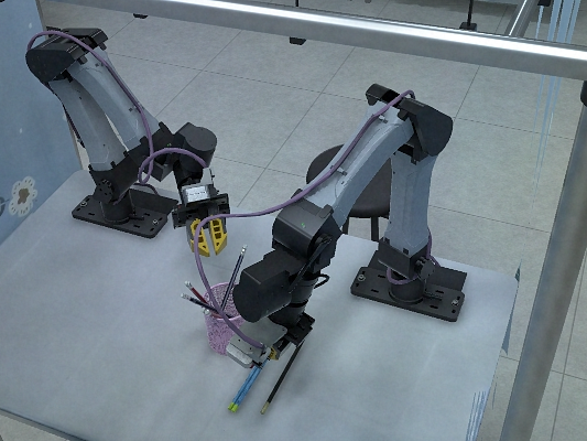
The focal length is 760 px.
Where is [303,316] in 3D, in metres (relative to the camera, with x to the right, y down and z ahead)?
(0.015, 0.144, 1.139)

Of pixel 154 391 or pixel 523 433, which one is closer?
pixel 523 433

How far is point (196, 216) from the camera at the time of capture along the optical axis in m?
1.309

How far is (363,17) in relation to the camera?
0.486 metres

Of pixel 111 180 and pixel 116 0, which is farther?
pixel 111 180

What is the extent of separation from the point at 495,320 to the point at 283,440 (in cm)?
44.0

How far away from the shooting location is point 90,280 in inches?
57.13

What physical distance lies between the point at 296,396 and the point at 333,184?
1.291 feet

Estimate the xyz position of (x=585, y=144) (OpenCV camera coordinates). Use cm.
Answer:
(18.1, -4.7, 47.3)

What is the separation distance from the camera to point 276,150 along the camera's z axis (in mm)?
3044

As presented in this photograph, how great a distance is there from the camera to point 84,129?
56.26 inches

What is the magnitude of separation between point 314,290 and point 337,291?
0.043 meters

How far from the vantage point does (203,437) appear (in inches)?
46.40

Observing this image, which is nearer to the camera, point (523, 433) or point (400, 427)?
point (523, 433)

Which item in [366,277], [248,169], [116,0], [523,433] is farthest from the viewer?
[248,169]

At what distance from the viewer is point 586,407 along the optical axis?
6.801 ft

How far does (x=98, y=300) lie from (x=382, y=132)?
2.179 feet

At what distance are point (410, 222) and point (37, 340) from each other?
0.683 m

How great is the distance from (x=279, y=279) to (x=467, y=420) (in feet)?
1.349

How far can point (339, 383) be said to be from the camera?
4.098 feet

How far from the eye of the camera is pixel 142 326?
1.357 m

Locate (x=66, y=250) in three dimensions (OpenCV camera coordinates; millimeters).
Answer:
(-454, 61, 1518)

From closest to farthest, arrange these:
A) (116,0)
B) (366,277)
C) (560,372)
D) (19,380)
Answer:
(116,0)
(19,380)
(366,277)
(560,372)
